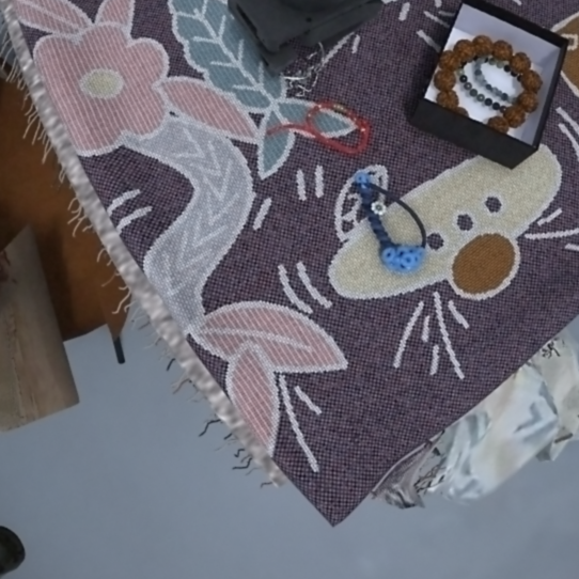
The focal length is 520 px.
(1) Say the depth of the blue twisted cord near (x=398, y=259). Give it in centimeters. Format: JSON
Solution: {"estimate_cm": 40.1}
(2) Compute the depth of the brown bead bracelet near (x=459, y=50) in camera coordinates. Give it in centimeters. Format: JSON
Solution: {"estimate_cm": 39.8}
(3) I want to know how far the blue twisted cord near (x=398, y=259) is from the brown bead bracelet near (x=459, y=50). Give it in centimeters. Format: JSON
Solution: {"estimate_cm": 19.1}
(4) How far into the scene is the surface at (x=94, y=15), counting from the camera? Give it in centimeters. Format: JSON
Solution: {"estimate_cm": 45.2}
